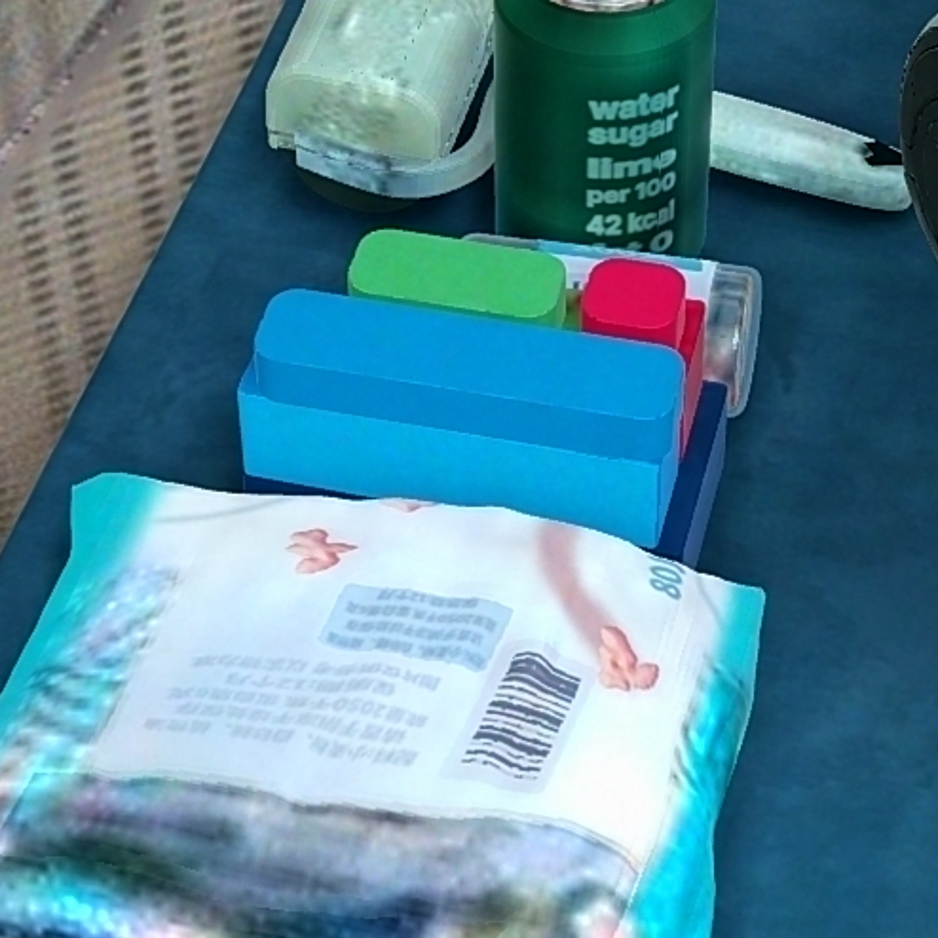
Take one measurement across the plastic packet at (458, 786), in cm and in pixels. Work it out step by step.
True span ≈ 18.5 cm
Opposite edges: (9, 676), (712, 849)
Span in the image = √((712 − 9)² + (849 − 676)²) = 724 px
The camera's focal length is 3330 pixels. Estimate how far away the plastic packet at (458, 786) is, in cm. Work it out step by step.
Distance = focal length × true span / span in the image = 3330 × 18.5 / 724 = 85.1 cm
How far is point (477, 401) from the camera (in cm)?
86.6
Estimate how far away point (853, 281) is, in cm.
101.0
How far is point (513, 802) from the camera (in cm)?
80.3
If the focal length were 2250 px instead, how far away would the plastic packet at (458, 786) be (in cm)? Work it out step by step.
Distance = focal length × true span / span in the image = 2250 × 18.5 / 724 = 57.5 cm
